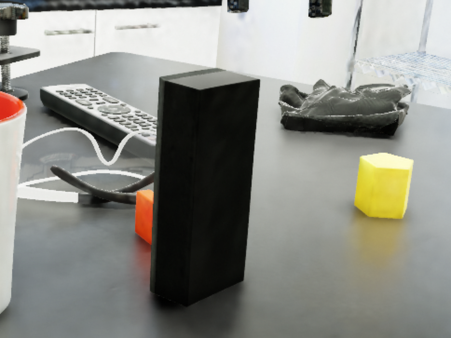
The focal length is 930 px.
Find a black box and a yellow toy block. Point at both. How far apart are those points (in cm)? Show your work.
Black box: at (225, 133), depth: about 50.7 cm
Yellow toy block: at (391, 179), depth: about 68.3 cm
Difference in the image plane: about 11.3 cm
Depth difference = 68.3 - 50.7 = 17.6 cm
Straight-line distance = sqrt(difference in the image plane^2 + depth difference^2) = sqrt(11.3^2 + 17.6^2) = 20.9 cm
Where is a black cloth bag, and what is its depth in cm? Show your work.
Pixel: (341, 114)
Opposite edges: (278, 104), (408, 109)
Size in pixels = sqrt((408 - 278)^2 + (109 - 104)^2) = 130 px
Real size: about 13.1 cm
Depth = focal length * real size / size in pixels = 930 * 13.1 / 130 = 93.7 cm
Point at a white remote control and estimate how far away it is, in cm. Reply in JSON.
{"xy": [92, 108], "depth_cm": 82.7}
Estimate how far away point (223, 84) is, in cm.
49.7
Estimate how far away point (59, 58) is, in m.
2.376
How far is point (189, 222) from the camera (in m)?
0.506
